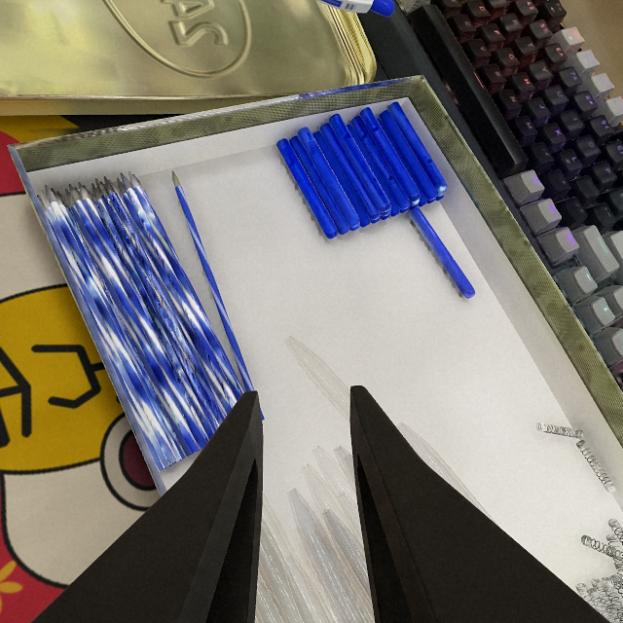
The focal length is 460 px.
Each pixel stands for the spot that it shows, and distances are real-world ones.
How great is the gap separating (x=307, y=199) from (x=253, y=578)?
17.5cm

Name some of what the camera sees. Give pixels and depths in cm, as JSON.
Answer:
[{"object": "clear barrel", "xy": [341, 605], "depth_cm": 15.3}, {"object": "blue cylinder", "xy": [402, 172], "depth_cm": 23.9}, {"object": "blue white stick", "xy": [120, 270], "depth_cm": 18.1}]

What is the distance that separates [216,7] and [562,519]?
1.049ft

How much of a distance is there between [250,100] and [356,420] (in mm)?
190

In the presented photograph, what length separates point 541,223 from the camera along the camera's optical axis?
25.7 centimetres

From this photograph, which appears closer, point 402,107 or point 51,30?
point 51,30

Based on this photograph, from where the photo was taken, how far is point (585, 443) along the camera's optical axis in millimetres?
241

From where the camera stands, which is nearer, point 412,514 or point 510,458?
point 412,514

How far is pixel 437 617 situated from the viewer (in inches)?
1.81

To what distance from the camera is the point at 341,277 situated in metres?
0.23

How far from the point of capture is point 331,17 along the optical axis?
0.936 ft

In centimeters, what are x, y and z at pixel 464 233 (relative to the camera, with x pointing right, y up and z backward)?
(8.6, 4.4, -26.1)

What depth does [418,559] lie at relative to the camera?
0.05 meters

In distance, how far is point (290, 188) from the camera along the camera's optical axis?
232mm

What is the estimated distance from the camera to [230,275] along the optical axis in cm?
20.5

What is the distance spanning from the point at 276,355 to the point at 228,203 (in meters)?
0.07

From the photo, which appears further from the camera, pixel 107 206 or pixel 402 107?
pixel 402 107

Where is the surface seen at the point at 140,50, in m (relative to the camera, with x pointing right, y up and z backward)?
(-0.083, 0.127, -0.226)
